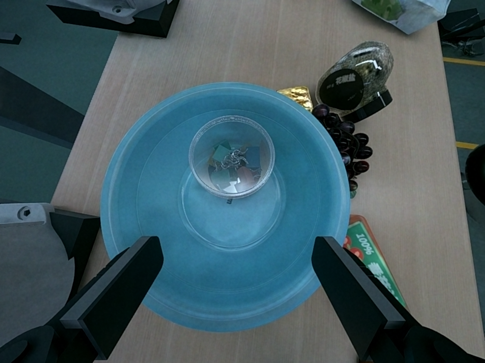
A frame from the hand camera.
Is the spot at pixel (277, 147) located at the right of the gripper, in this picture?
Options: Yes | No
Yes
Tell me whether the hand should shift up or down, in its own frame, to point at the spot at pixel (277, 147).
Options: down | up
up
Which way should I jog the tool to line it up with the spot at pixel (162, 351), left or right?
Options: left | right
left
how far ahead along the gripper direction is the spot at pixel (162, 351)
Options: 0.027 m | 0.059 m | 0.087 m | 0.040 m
0.027 m
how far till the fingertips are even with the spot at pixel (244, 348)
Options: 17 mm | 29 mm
29 mm
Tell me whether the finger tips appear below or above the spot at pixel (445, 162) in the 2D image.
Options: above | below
below
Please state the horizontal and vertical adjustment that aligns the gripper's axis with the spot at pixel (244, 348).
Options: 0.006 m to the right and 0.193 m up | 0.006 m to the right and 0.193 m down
0.006 m to the right and 0.193 m down
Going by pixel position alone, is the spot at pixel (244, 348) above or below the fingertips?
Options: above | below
below
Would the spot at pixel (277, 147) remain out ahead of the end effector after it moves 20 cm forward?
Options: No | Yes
No
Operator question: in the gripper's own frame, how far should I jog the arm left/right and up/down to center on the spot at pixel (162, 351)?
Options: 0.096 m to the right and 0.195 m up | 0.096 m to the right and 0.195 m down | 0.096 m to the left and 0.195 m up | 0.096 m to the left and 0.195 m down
0.096 m to the left and 0.195 m down
